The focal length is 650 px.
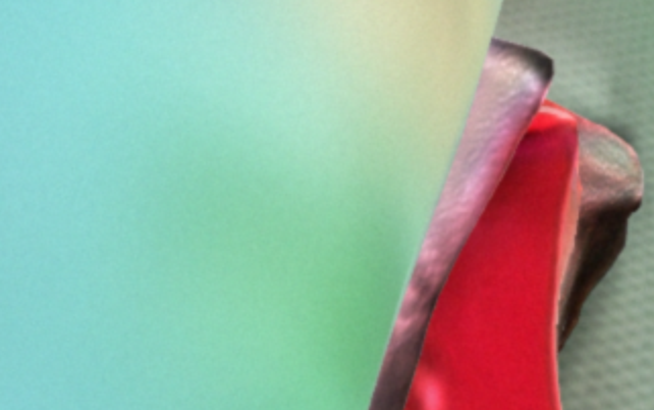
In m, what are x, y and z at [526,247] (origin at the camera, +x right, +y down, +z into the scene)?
(0.063, 0.014, 0.202)

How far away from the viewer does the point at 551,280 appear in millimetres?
207

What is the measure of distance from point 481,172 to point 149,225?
0.468 ft

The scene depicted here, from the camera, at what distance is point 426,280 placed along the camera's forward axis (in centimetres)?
16.8

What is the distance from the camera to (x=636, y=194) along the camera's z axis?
261 mm

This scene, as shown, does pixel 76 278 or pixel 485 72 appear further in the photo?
pixel 485 72

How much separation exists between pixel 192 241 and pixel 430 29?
0.05 meters

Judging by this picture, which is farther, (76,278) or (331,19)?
(331,19)

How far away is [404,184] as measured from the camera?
77 mm

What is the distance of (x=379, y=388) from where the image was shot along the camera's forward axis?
15.6 centimetres

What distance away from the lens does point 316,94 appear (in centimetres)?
6.0

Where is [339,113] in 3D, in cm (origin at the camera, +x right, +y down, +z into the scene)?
(0.1, -0.9, 6.3)

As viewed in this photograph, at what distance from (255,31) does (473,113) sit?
0.13 m

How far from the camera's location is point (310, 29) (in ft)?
0.20

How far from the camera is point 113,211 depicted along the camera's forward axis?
43 millimetres

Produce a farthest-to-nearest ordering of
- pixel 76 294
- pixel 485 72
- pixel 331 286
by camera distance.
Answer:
pixel 485 72
pixel 331 286
pixel 76 294

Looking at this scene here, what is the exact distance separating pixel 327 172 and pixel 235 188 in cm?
1.2

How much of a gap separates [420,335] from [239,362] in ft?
0.39

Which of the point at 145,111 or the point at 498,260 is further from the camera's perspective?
the point at 498,260

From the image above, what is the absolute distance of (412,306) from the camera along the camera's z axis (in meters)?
0.17

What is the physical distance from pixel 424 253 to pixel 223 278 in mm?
126

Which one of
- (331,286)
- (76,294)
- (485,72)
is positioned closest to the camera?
(76,294)

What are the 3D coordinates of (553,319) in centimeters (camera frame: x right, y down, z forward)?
(7.3, 3.7, 20.6)
